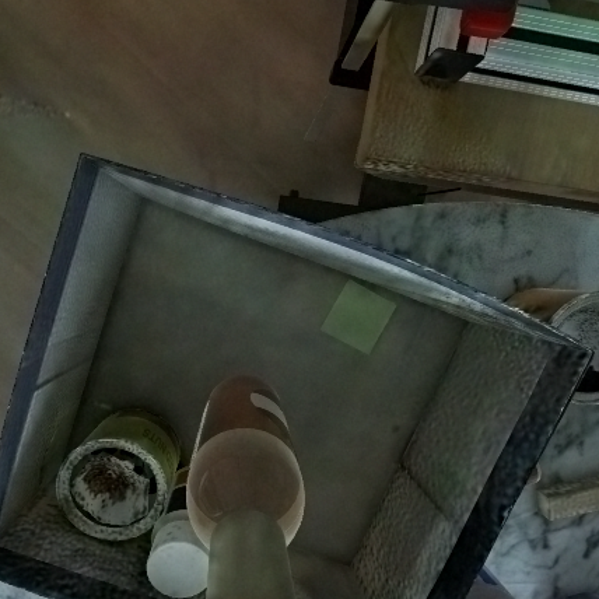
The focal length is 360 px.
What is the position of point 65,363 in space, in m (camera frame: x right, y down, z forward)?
(-0.175, 0.048, 0.232)

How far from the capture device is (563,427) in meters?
0.374

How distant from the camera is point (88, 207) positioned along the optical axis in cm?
19.9

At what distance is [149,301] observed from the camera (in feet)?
0.964

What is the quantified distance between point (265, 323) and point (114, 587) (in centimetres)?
22.7

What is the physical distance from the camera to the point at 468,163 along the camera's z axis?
36.4cm

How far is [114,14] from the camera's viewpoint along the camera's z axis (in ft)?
3.071

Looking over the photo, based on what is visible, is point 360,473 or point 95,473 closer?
point 95,473

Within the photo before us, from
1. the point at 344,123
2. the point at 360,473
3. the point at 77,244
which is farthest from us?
the point at 344,123

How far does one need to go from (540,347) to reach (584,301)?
0.192 ft

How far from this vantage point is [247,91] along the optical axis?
101.1cm

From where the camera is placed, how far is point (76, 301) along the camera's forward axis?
0.724ft

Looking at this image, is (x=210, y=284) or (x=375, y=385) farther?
(x=375, y=385)

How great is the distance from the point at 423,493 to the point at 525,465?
95mm

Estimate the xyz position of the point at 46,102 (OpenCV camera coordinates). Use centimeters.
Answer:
(-69.4, -52.4, 91.5)

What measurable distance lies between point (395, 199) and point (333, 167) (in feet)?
0.658

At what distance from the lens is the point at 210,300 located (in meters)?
0.303
